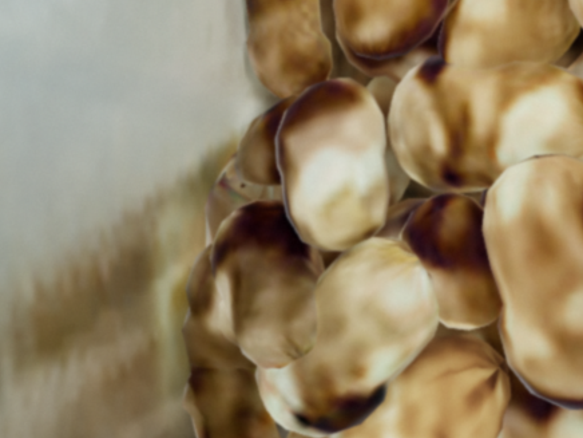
**Question:** For this image, is the spot at [4, 338] less than 10 cm away from the camera? Return a boolean.
**Answer:** False

**Question:** How far is the spot at [468, 427] from where the picture was taken in centimetres?
**Answer:** I'd say 19 cm.

**Question:** From where this photo was taken, how far away is the spot at [467, 296] in centimetres?
**Answer:** It's roughly 19 cm from the lens.

**Question:** How far from the spot at [579, 10] is the spot at [467, 296] in centimetres?
**Answer:** About 5 cm, straight-line.

**Question:** Depth of the spot at [468, 204] from the viewer in centimetres?
**Answer:** I'd estimate 19 cm.

**Question:** What's the distance from my viewpoint to the spot at [579, 10] in centimetres?
**Answer:** Roughly 19 cm from the viewpoint.

